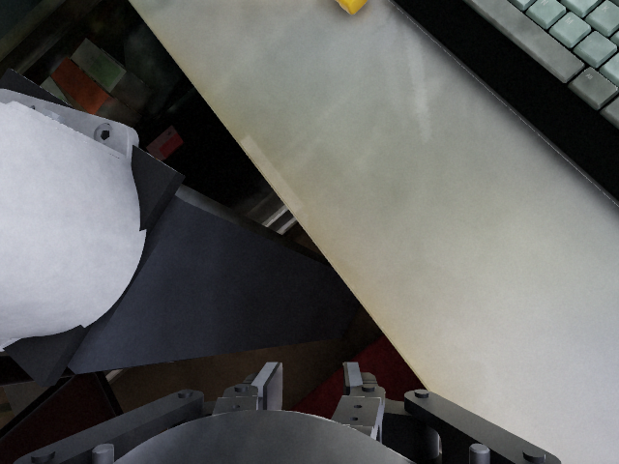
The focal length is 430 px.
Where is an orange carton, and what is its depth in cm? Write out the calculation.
Position in the image: (83, 82)
Edge pixels: (85, 110), (103, 88)
Size in pixels = sqrt((103 - 85)^2 + (110 - 88)^2) = 28 px
Actual size ≈ 4.2 cm
Distance from the camera = focal length * actual size / size in pixels = 430 * 4.2 / 28 = 64.5 cm
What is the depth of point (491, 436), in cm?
11.6
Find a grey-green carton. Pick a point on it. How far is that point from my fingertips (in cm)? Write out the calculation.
Where the fingertips would meet: pixel (311, 388), depth ≈ 19.1 cm
Grey-green carton: pixel (104, 75), depth ≈ 64.1 cm
Forward = object depth - fingertip depth = 64.1 - 19.1 = 45.0 cm
Right of the fingertips ≈ -34.0 cm
Down from the fingertips ≈ -30.5 cm
Straight-line distance = sqrt(forward^2 + right^2 + down^2) = sqrt(45.0^2 + (-34.0)^2 + (-30.5)^2) = 64.1 cm
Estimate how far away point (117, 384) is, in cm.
112.0
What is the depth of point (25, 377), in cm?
62.1
